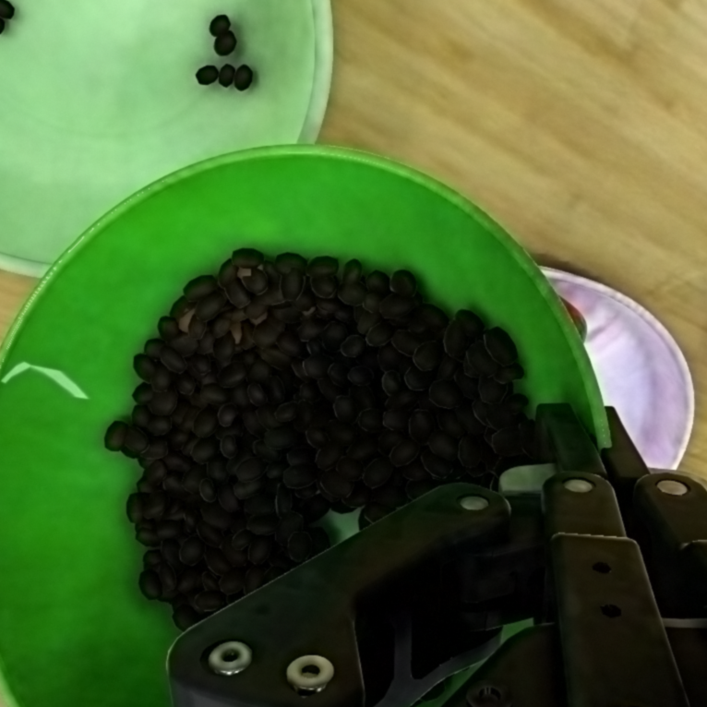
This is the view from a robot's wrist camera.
Operator: Can you tell me which is farther away, point [615, 80] or point [552, 661]?
Robot: Point [615, 80] is more distant.
Operator: Estimate how far from the lens point [209, 349] is. I need it in meters.
Robot: It's 0.23m away.
Operator: In terms of distance from the camera, by what margin does point [420, 107] exceed point [128, 406]? I need it in meters.
Robot: 0.06m, approximately.
Operator: How much farther off is point [209, 567] than point [496, 661]? I need it in meters.
Robot: Approximately 0.13m.
Operator: If you stretched a string from point [420, 107] straight to point [209, 349], how long would it be? I need it in meters.
Robot: It's about 0.13m.
